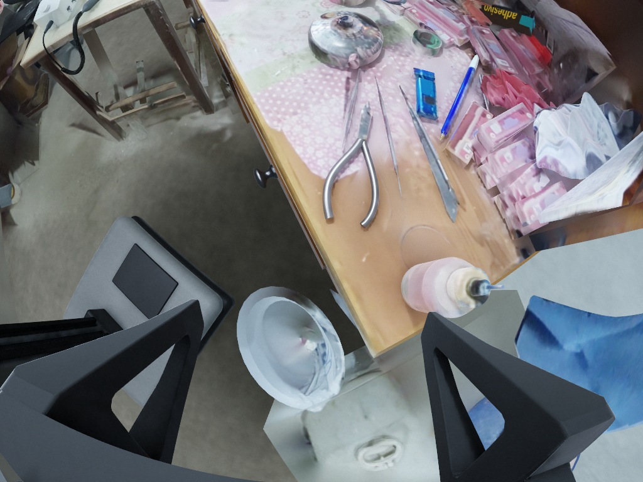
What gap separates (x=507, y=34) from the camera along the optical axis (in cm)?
28.1

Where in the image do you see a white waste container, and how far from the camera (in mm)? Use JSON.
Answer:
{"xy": [291, 327], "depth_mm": 836}

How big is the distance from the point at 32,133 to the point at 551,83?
6.584 feet

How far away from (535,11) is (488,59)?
0.10 meters

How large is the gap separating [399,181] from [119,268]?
87.6cm

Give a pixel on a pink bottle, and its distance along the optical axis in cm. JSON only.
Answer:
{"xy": [431, 294], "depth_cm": 20.4}

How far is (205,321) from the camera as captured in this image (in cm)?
80.3

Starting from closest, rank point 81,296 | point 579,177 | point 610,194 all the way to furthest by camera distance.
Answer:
point 610,194
point 579,177
point 81,296

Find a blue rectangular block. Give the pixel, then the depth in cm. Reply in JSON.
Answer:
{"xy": [429, 100], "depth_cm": 29.6}

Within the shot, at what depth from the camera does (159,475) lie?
0.03 m

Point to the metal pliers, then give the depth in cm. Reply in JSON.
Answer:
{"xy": [368, 109], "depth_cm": 29.6}

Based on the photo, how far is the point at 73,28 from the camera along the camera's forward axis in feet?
1.53

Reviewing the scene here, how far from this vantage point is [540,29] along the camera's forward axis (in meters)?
0.25

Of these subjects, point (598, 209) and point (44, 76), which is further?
point (44, 76)

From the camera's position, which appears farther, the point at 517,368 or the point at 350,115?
the point at 350,115

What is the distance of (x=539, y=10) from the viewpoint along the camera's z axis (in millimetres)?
233

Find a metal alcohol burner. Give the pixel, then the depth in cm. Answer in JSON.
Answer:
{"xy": [351, 30], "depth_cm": 28.4}

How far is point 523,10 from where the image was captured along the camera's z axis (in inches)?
10.26

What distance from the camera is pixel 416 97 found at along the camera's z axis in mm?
300

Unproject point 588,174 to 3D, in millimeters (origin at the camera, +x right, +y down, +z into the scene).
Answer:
(276, -69, 228)

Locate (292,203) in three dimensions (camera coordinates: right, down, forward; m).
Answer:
(-0.030, -0.040, 0.317)

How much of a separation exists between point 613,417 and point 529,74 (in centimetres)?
42.1
